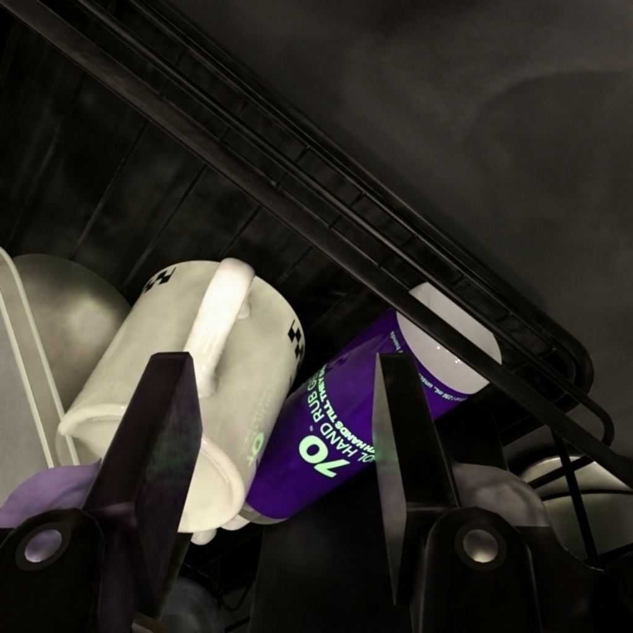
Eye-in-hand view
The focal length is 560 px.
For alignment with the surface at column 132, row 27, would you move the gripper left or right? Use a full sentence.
In this image, the surface at column 132, row 27 sits on the gripper's left.
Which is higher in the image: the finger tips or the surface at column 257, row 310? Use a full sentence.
In the image, the surface at column 257, row 310 appears higher than the finger tips.
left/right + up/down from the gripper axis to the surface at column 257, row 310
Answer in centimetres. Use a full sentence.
To center the surface at column 257, row 310 on the tool axis, the gripper moves 1.9 centimetres left and 5.2 centimetres down.
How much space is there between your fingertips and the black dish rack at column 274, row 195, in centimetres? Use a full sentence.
The black dish rack at column 274, row 195 sits 5.6 centimetres from the gripper's fingertips.
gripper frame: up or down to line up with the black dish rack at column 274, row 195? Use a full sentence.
To aim directly at the black dish rack at column 274, row 195, the end effector must shift, in its own frame, up.
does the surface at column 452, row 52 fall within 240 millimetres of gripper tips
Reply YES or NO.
YES
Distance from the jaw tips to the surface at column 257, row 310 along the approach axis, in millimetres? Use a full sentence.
Along the tool axis, the surface at column 257, row 310 sits beyond the tool tip by 118 millimetres.
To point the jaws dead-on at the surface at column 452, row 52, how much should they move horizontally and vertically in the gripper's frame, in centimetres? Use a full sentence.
The in-plane displacement from the gripper axis to the surface at column 452, row 52 amounts to 6.1 centimetres right and 4.3 centimetres up.
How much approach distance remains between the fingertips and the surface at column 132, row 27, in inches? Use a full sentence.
The forward distance from the fingertips along the gripper's axis to the surface at column 132, row 27 is 6.5 inches.
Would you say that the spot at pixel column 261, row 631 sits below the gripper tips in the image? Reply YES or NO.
YES.
